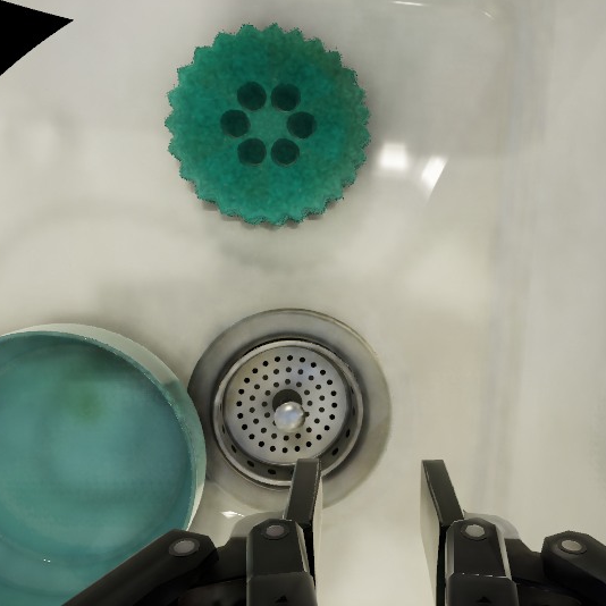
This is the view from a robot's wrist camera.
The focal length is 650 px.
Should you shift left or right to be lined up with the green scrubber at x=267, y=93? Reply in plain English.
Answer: Hmm, left.
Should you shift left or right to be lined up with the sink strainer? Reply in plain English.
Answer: Hmm, left.
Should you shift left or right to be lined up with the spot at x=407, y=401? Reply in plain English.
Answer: Hmm, right.
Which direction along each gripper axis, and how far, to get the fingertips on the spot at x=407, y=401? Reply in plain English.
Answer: Move the gripper 0.027 m right, 0.035 m down and 0.176 m forward.
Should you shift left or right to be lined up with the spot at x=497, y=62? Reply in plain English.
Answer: Hmm, right.
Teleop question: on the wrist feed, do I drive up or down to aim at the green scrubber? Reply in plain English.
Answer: Up, toward the green scrubber.
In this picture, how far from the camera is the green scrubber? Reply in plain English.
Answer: About 0.311 m from the camera.
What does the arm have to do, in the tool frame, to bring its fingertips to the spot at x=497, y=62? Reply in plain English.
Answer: Using the gripper's own axes, the move from the fingertips to the spot at x=497, y=62 is 0.074 m right, 0.150 m up and 0.190 m forward.
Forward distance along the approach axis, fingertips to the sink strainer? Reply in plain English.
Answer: 0.185 m.
